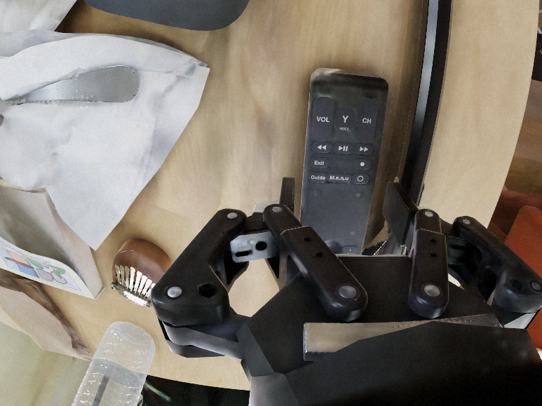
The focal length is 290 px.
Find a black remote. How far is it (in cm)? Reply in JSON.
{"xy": [338, 121], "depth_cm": 15.7}
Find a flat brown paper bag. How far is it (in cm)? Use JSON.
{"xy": [34, 302], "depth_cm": 24.0}
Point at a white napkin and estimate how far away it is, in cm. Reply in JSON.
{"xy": [92, 189], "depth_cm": 18.1}
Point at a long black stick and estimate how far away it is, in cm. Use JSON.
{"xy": [432, 93], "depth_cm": 14.0}
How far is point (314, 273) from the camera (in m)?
0.08
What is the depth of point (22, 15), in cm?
12.3
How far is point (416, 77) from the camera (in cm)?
14.5
